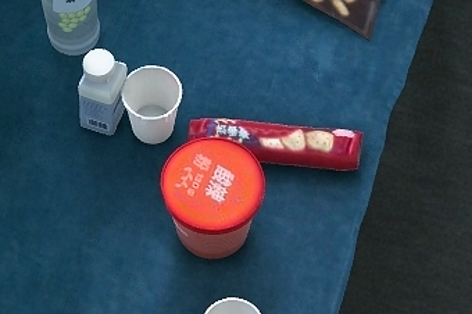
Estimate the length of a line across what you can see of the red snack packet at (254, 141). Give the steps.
True size: about 20.9 cm
Edges: (187, 136), (360, 151)
Apparent size = sqrt((360 - 187)^2 + (151 - 136)^2) = 174 px
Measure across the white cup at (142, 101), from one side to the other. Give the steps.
True size: about 6.9 cm
Edges: (121, 96), (177, 111)
Apparent size = sqrt((177 - 121)^2 + (111 - 96)^2) = 58 px
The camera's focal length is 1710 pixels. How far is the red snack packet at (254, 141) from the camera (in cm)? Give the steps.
Depth = focal length * true size / apparent size = 1710 * 20.9 / 174 = 205.4 cm
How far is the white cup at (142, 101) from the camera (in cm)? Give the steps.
Depth = focal length * true size / apparent size = 1710 * 6.9 / 58 = 203.4 cm
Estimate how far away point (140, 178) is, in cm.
206.8
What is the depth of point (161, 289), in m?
2.014
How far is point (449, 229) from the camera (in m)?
2.902
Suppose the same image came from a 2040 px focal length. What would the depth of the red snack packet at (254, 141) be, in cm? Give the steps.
Depth = focal length * true size / apparent size = 2040 * 20.9 / 174 = 245.0 cm
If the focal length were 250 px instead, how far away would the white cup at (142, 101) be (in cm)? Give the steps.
Depth = focal length * true size / apparent size = 250 * 6.9 / 58 = 29.7 cm
